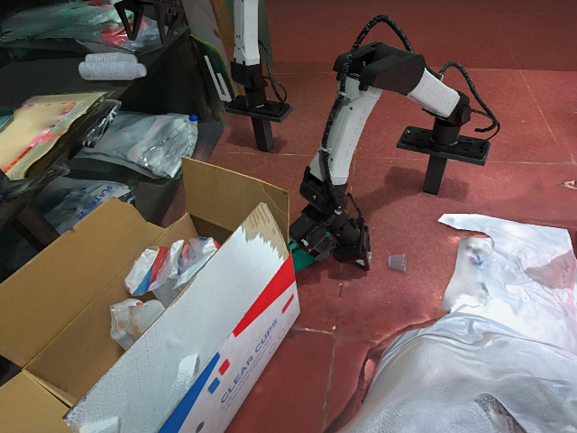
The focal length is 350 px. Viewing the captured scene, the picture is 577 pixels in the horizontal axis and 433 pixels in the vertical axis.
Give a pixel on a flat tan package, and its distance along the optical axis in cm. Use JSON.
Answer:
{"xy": [21, 136], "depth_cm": 65.8}

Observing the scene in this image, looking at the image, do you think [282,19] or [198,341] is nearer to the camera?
[198,341]

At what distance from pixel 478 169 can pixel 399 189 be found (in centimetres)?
24.7

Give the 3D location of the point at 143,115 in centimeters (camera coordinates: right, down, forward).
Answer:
(-51.8, -36.3, 126.0)

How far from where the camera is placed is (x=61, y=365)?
587 millimetres

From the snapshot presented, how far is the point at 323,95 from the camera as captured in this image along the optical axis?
1435 millimetres

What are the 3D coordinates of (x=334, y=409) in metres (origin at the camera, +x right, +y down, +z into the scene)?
(0.085, 0.354, 0.642)

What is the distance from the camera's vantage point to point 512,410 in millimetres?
376

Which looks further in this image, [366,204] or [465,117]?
[366,204]

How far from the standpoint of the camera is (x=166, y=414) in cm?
46.0

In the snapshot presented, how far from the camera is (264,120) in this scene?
112.8 centimetres

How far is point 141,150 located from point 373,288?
76.3 cm

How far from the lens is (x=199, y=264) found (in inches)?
24.48

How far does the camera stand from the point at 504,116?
1.194 metres

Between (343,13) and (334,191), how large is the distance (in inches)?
73.48

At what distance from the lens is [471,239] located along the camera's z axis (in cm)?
85.6

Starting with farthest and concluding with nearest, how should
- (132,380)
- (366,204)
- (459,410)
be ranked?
(366,204), (132,380), (459,410)

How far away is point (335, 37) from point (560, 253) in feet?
4.909
